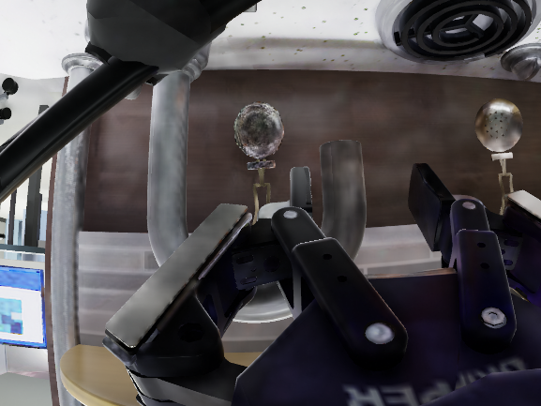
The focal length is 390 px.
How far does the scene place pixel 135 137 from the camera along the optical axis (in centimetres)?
32.5

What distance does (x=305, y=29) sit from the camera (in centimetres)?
27.6

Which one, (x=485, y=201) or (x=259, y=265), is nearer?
(x=259, y=265)

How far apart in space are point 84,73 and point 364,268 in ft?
0.918

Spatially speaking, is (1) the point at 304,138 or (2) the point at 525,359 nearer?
(2) the point at 525,359

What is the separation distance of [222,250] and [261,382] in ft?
0.138

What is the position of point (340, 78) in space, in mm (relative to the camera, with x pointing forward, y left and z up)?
(341, -64, 113)

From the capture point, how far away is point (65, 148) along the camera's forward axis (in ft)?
0.946

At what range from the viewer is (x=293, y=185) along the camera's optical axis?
14.8 cm

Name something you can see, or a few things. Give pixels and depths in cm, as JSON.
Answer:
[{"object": "tap spout", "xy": [166, 198], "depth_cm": 17.7}, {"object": "hanging utensil", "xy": [255, 121], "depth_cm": 27.7}]

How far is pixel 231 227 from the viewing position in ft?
0.364

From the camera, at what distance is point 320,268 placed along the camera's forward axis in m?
0.092

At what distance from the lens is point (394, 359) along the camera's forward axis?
0.230ft

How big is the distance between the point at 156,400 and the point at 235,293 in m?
0.046

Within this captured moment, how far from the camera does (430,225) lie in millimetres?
139

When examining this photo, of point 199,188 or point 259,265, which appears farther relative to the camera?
point 199,188

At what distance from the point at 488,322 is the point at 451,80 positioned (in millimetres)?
339

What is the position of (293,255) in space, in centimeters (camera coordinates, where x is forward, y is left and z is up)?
(10.4, -0.6, -1.4)
